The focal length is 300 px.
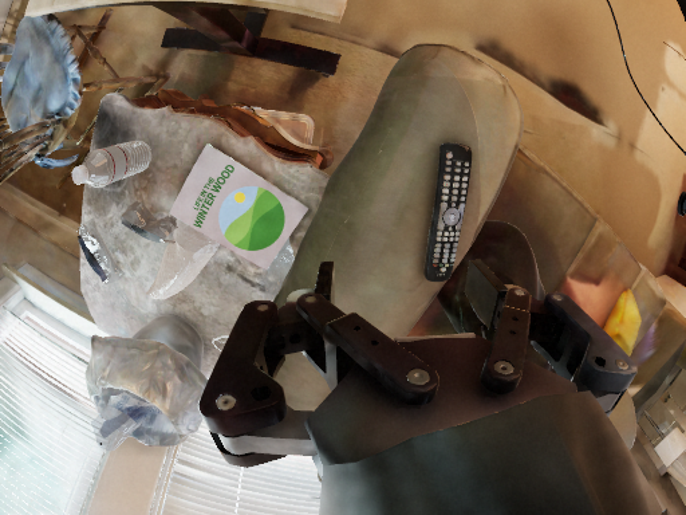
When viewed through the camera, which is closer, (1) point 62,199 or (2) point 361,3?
(2) point 361,3

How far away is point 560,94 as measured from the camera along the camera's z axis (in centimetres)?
95.2

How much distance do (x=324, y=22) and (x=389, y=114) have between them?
74.6 cm

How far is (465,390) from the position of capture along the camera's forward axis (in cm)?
7.3

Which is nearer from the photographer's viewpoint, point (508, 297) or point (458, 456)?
point (458, 456)

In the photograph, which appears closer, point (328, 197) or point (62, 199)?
point (328, 197)

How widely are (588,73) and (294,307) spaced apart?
1.657 m

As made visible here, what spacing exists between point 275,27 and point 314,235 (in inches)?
33.01

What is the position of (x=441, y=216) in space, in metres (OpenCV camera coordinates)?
(0.138, -0.057, 0.406)

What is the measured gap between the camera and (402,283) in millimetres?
476

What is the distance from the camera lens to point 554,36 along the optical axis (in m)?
0.830

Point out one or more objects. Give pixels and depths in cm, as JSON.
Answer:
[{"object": "blue chair cushion", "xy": [50, 78], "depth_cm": 43.3}, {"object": "clear plastic packet", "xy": [138, 221], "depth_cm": 50.7}, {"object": "black remote control", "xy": [458, 157], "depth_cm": 37.2}, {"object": "pale magazine", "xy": [255, 221], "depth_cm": 55.6}]

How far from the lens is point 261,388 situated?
0.075m

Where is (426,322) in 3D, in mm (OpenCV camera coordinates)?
(249, 193, 863)

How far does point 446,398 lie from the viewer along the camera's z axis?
7.1 centimetres

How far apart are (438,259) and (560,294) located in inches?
12.81

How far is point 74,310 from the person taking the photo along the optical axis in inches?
27.85

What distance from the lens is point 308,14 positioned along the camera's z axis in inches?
11.94
